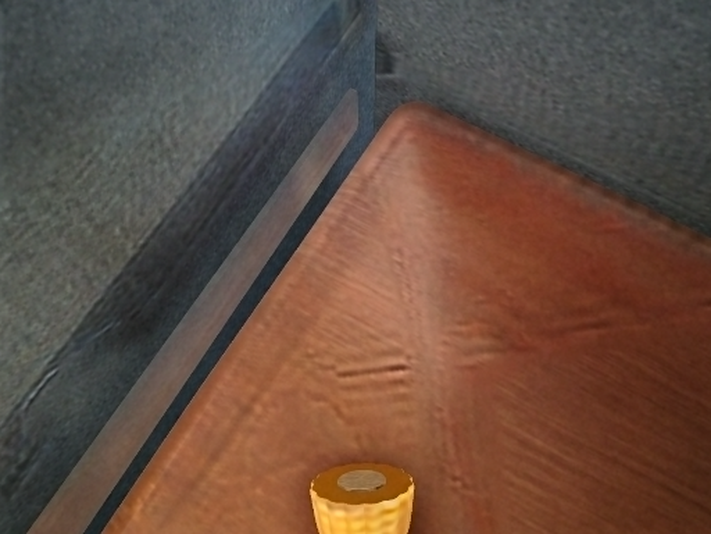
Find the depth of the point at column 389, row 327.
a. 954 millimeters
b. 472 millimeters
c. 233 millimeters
c
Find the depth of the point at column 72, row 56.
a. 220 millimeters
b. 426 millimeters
a
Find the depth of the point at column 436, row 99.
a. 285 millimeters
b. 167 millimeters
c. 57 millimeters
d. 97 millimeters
a
